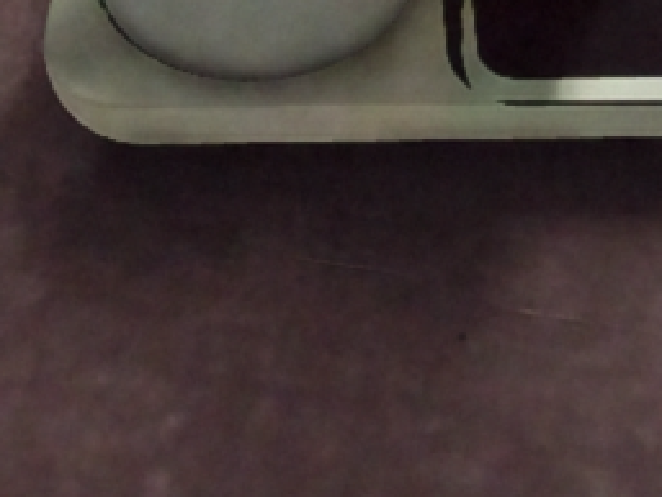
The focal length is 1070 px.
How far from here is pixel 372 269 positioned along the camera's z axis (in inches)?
19.69

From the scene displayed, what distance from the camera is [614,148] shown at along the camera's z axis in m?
0.53

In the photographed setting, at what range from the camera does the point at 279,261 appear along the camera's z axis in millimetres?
503

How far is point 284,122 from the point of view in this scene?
1.591 ft

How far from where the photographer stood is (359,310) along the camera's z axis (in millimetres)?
491

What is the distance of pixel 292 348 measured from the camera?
48.3 centimetres

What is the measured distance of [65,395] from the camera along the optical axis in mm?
477

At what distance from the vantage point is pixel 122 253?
0.51m

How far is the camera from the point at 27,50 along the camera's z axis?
564mm
